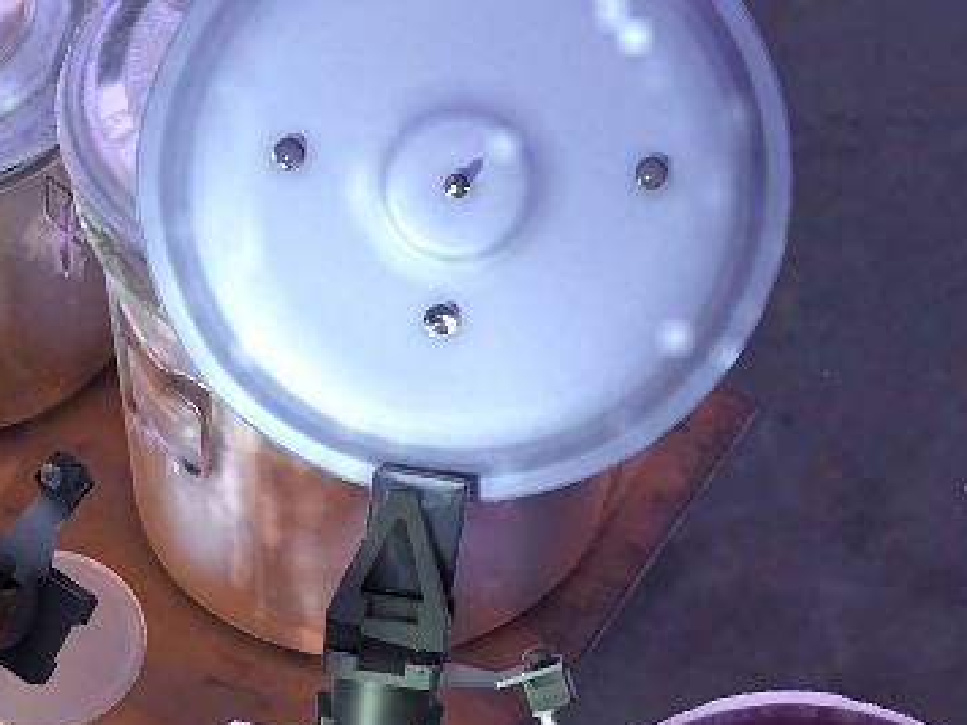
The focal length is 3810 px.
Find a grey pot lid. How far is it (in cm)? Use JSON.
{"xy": [623, 191], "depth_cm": 203.9}
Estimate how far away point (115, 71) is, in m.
2.317
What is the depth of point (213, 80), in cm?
207.7
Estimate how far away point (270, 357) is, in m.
2.091
